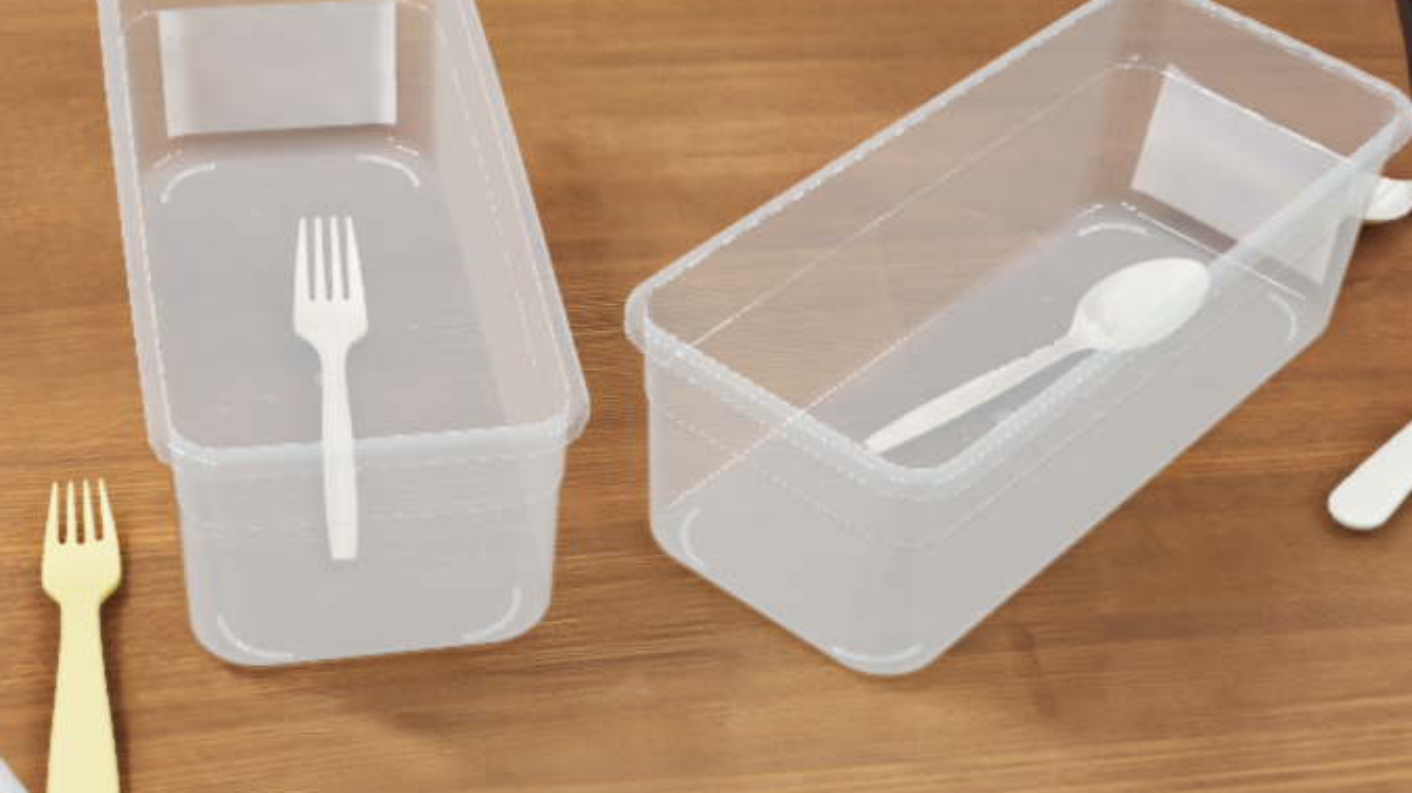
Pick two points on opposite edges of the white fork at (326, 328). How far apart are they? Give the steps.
True size ≈ 2.7 cm
Opposite edges: (295, 333), (367, 323)
Size in the image = √((367 - 295)² + (333 - 323)²) = 73 px
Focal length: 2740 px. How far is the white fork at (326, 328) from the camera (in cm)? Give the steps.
Distance from the camera = focal length × true size / size in the image = 2740 × 2.7 / 73 = 101.3 cm
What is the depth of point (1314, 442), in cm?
101.4
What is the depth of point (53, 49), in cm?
113.3
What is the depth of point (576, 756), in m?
0.863
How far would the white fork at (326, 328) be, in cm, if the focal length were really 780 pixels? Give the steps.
Distance from the camera = focal length × true size / size in the image = 780 × 2.7 / 73 = 28.8 cm
